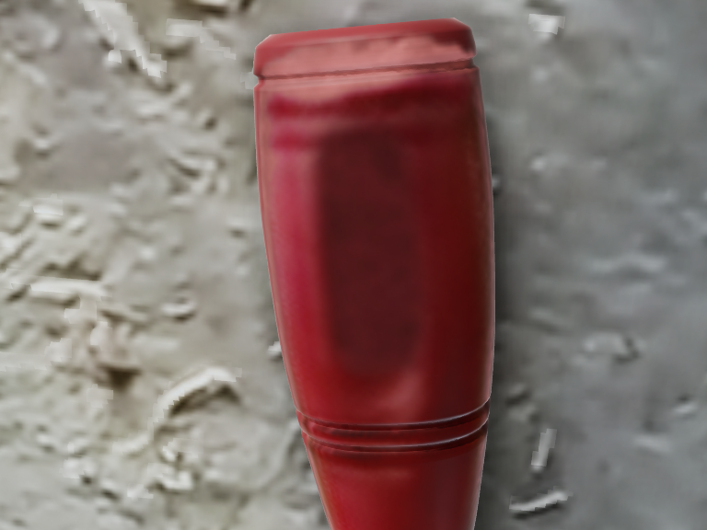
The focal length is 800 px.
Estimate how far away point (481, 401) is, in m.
0.129
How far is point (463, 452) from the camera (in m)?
0.129
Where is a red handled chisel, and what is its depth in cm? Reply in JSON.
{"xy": [413, 303], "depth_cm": 12.0}
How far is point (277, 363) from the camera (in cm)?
15.2
